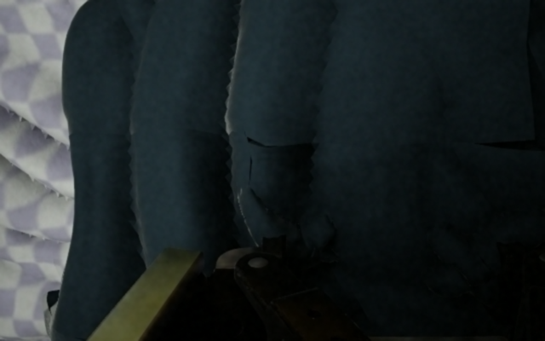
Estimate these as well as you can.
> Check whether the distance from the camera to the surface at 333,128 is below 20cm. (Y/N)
Y
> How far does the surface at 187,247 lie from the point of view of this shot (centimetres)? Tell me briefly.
Seen from the camera, the surface at 187,247 lies at a depth of 14.9cm.
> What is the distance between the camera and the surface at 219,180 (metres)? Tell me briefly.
Seen from the camera, the surface at 219,180 lies at a depth of 0.161m.
